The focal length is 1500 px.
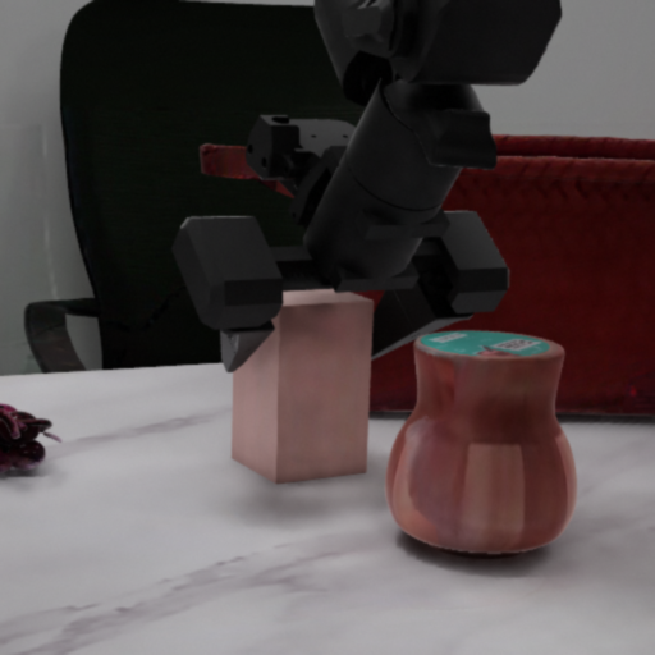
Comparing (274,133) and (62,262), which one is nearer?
(274,133)

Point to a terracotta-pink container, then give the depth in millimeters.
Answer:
(489, 435), 712 millimeters

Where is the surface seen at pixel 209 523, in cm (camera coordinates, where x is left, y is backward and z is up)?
(6.1, -77.3, -10.1)

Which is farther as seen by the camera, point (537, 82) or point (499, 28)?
point (537, 82)

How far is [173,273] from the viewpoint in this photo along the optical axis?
1.695 metres

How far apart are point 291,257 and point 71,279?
1.077m

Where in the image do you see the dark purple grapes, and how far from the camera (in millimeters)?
(15,425), 812 millimeters

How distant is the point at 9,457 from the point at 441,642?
1.036 ft

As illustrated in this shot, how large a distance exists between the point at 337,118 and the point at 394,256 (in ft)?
3.513

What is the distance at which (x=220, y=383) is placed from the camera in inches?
42.82

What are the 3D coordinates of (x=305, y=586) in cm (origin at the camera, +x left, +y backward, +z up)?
(1.0, -68.9, -11.9)

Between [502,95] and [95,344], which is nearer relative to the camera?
[95,344]

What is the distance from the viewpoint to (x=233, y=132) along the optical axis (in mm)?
1769

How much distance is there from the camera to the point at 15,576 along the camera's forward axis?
2.263 feet

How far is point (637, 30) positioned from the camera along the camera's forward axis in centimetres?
208.2

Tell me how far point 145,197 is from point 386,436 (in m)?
0.817

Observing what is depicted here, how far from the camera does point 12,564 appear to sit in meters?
0.704

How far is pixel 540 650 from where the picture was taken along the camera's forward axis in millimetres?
625

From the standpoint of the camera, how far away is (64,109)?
66.38 inches
